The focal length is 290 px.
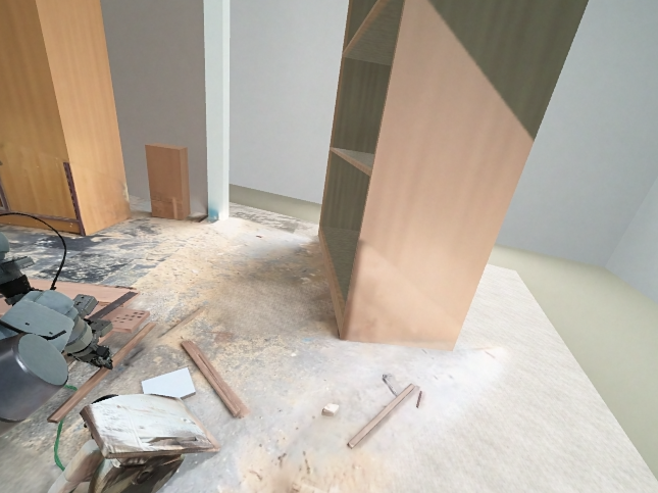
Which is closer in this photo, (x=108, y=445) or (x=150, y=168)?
(x=108, y=445)

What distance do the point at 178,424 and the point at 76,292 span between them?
80.8 cm

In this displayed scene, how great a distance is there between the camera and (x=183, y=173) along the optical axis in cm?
231.9

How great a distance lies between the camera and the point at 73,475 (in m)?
0.530

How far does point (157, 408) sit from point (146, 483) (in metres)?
0.166

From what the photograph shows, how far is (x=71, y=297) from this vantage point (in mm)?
1136

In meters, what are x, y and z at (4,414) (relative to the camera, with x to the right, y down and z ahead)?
(-0.356, 0.186, 0.315)

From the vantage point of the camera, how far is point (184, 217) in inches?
94.99

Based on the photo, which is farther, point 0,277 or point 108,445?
point 0,277

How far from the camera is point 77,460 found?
1.770 feet

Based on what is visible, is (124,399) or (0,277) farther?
(0,277)

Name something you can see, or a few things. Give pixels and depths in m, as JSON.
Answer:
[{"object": "thin brown batten", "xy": [225, 397], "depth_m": 0.903}, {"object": "brown rectangular block", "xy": [169, 194], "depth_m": 2.315}]

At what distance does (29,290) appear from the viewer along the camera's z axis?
82.7cm

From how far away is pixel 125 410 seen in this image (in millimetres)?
657

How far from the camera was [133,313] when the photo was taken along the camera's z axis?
3.596 ft

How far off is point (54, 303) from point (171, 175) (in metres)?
1.887

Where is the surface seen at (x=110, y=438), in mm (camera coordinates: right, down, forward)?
(-418, 371, 548)

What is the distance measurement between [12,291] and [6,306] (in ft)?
1.277
